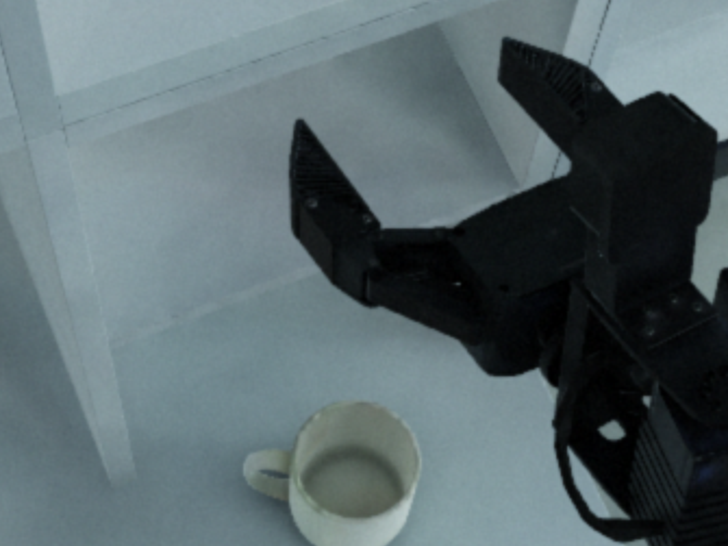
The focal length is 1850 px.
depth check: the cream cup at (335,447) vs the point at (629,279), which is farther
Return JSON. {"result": "cream cup at (335,447)"}
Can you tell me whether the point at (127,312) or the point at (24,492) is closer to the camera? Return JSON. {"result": "point at (127,312)"}
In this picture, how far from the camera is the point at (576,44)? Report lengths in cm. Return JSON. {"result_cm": 92.4}
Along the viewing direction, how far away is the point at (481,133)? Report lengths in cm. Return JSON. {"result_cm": 108.4}
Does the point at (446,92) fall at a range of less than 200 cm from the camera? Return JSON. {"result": true}
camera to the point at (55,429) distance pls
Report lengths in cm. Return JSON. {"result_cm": 126.8}
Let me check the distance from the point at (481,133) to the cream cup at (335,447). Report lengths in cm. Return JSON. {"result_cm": 28.0}
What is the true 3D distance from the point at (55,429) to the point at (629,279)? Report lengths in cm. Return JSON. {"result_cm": 67.1}
